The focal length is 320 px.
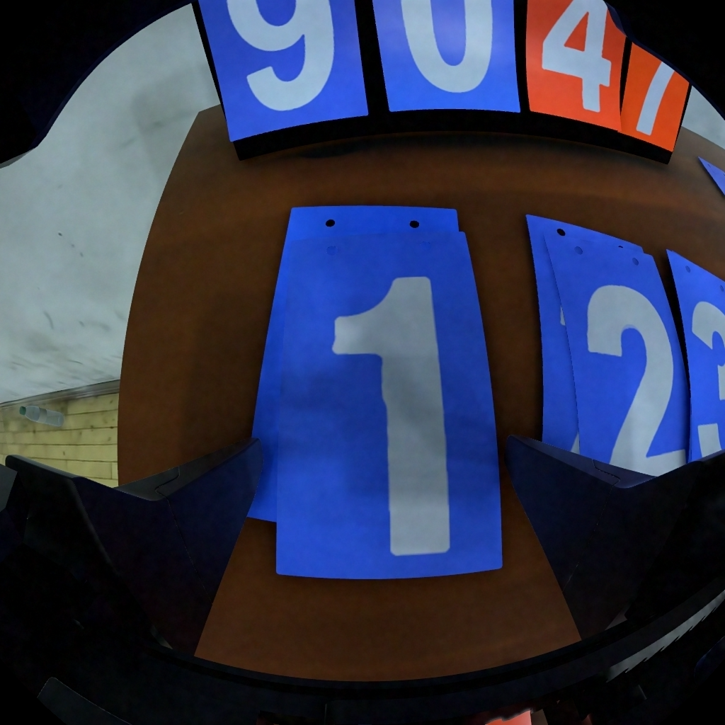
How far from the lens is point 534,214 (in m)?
0.141

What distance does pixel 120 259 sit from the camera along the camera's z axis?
40.4 cm

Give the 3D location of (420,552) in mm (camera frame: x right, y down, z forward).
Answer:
(20, 65, 96)

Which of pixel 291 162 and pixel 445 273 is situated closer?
pixel 445 273

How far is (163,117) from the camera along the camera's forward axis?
22.0 cm

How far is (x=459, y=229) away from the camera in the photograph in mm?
140

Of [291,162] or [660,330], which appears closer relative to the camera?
[660,330]

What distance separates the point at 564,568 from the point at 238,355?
139 millimetres

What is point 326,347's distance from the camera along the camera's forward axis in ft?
0.405

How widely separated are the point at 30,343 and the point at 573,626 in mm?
1132

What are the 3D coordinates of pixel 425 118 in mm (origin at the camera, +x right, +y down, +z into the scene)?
(39, -151, 158)

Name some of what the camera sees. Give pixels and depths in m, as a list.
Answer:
- blue card (393, 490): 0.105 m
- clear water bottle (37, 413): 0.798 m

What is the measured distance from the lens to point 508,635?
0.086 metres

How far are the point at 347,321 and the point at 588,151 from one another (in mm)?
222

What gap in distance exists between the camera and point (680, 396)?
0.102 metres

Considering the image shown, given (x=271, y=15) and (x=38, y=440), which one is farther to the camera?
(x=38, y=440)

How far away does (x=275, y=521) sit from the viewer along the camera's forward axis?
4.10 inches

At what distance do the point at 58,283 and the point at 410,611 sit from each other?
70.6 centimetres
